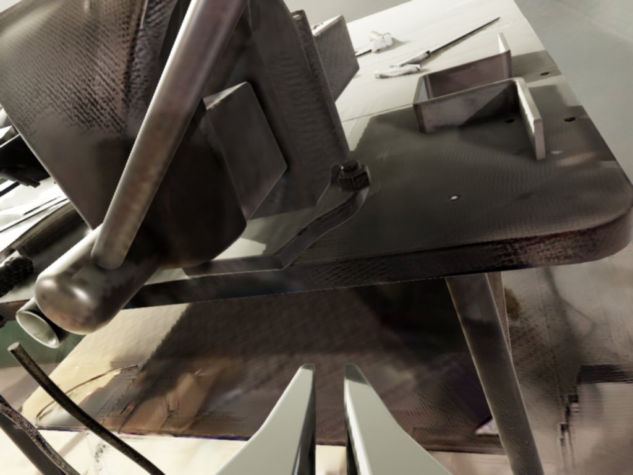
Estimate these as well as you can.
**If I'm looking through this camera, how far away is the bent metal strip near x=436, y=101? Round it. Tell me briefly.**
Close to 33 cm.

**If I'm looking through this camera, how far away is the spot at pixel x=579, y=66? Round it. Tell me briefly.**
Close to 137 cm.

**If I'm looking through this camera, how far away is the spot at pixel x=614, y=232? Round it. Tell me briefly.**
Close to 19 cm.

**If I'm looking through this camera, how far away is the thin curved tube near x=16, y=417? Round it. Tell me briefly.**
Close to 41 cm.

**If I'm looking through this camera, how far away is the spot at pixel x=499, y=344? Round it. Tell me briefly.**
Close to 39 cm.

